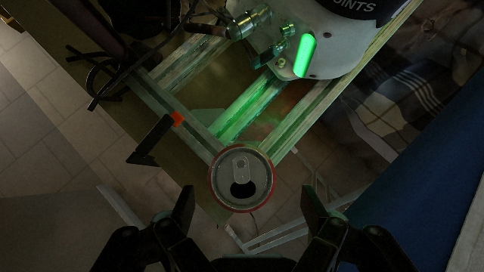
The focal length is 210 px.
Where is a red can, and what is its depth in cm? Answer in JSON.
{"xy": [249, 172], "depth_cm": 17.7}
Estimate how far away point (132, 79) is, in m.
0.32
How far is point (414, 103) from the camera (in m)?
0.62
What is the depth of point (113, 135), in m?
1.15
